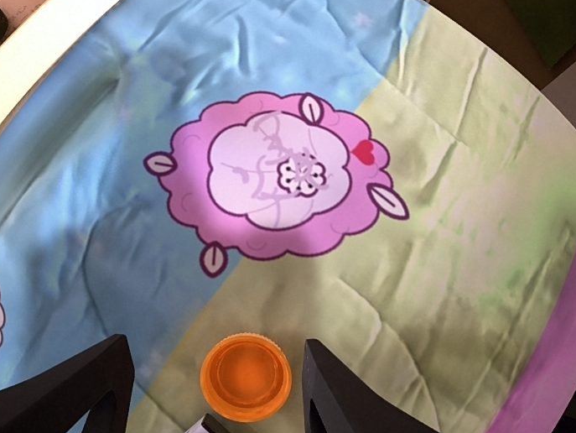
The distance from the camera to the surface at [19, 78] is 132mm.
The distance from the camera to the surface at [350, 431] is 45mm.
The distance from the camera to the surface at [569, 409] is 544mm.
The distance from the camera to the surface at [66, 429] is 49mm.
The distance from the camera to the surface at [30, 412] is 40mm.
